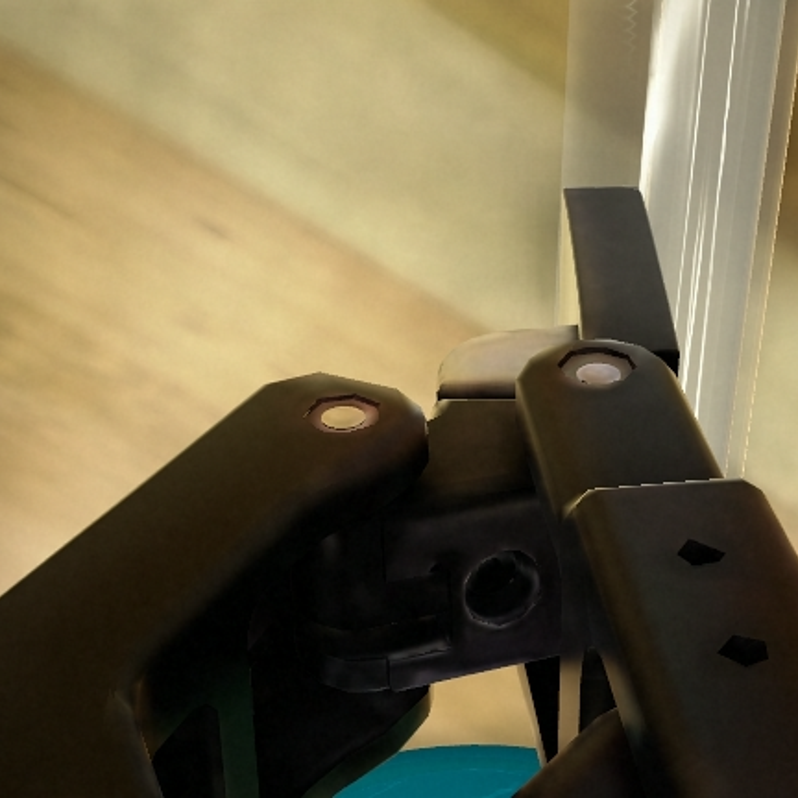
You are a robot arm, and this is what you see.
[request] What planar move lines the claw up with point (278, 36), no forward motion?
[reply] Left by 4.8 cm, up by 2.4 cm
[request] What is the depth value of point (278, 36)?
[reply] 16.4 cm
